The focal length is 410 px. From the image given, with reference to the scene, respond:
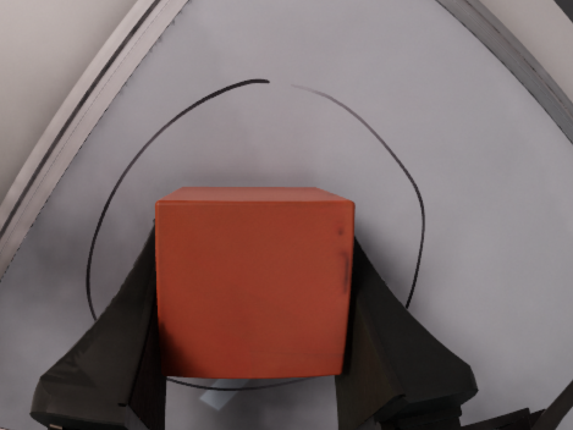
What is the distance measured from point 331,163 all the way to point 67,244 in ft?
0.350

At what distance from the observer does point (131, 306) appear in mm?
98

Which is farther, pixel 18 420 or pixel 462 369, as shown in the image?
pixel 18 420

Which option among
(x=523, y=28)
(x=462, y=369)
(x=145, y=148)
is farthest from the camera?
(x=523, y=28)

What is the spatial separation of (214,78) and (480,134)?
0.369 ft

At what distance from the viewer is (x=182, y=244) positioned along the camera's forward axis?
0.321 ft

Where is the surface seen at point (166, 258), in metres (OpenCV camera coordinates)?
(-0.029, 0.011, 0.098)

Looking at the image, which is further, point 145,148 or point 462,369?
point 145,148

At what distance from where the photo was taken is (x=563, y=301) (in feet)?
0.589

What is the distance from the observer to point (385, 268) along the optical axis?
15.9 cm

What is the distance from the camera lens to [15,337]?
0.476 feet

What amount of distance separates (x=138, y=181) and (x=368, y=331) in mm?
96

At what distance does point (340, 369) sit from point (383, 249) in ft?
0.204

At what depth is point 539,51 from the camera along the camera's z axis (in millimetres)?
175

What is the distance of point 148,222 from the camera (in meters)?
0.145

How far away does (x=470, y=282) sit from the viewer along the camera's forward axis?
167mm

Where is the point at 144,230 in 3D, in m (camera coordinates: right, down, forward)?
(-0.052, 0.006, 0.145)
